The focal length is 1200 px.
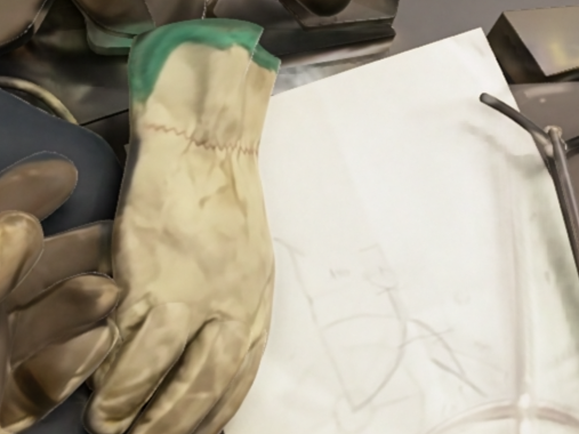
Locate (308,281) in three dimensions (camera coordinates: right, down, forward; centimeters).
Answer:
(1.1, 3.6, 68.0)

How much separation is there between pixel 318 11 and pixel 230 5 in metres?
0.060

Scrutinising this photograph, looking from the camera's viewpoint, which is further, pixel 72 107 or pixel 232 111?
pixel 72 107

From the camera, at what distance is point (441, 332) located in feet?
2.235

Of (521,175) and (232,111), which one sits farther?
(521,175)

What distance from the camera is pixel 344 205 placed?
2.280 ft

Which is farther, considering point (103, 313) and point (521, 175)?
point (521, 175)

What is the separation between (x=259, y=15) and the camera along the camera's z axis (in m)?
0.735

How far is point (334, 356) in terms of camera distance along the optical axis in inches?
26.38

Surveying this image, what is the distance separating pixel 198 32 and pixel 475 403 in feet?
0.837

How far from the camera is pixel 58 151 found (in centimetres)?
63.6

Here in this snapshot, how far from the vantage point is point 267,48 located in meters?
0.739

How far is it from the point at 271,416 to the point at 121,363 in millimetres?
97

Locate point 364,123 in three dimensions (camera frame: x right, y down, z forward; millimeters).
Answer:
(44, -55, 710)

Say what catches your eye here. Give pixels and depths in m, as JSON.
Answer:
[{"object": "tan leather glove", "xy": [178, 75], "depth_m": 0.607}]

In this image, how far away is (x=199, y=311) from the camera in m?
0.606

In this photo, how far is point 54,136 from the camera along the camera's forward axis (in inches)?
25.17

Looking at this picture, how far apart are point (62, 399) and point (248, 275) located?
113 millimetres
